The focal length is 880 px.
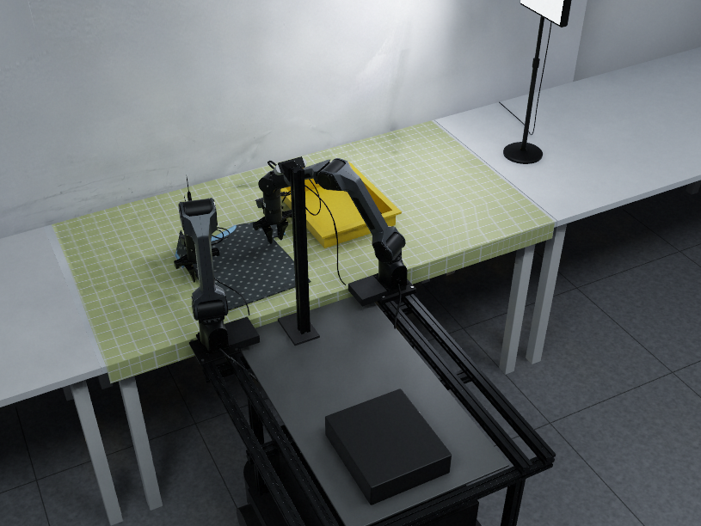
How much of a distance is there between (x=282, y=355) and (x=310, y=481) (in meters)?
0.49

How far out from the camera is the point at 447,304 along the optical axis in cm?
385.8

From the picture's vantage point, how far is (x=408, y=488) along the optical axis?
85.63 inches

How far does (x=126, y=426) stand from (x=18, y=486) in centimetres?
43.8

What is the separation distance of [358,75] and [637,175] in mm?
1105

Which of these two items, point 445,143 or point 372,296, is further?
point 445,143

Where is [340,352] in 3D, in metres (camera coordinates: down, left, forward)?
(0.265, 0.031, 2.573)

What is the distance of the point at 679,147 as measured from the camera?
3451 mm

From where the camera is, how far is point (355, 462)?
2.16 m

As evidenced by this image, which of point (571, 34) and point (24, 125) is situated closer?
point (24, 125)

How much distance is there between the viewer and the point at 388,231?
2.67m

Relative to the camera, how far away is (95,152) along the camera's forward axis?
9.752ft

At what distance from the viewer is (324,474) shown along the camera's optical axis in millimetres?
2218

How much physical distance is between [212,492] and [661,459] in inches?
63.57

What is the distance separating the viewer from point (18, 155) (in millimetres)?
2846

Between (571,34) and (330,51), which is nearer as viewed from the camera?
(330,51)

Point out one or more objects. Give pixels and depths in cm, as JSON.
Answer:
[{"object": "flat black box", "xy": [395, 455], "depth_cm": 217.7}]

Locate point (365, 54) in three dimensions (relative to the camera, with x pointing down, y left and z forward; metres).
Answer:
(-0.777, -0.054, 3.291)
